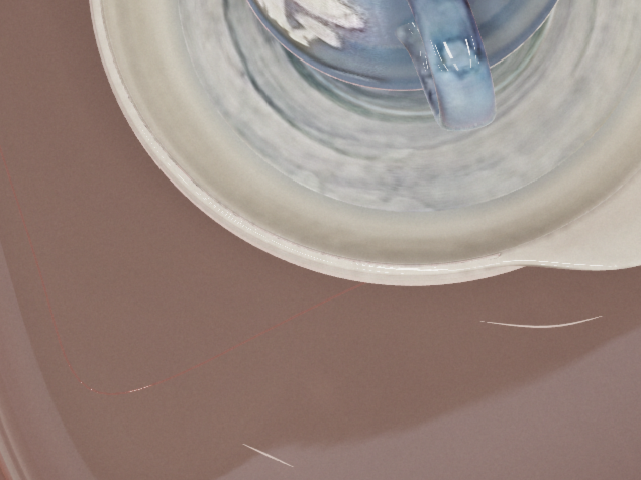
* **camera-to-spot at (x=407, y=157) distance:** 1.38m
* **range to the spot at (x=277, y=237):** 1.35m
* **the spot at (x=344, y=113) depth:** 1.38m
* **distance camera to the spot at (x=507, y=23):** 1.30m
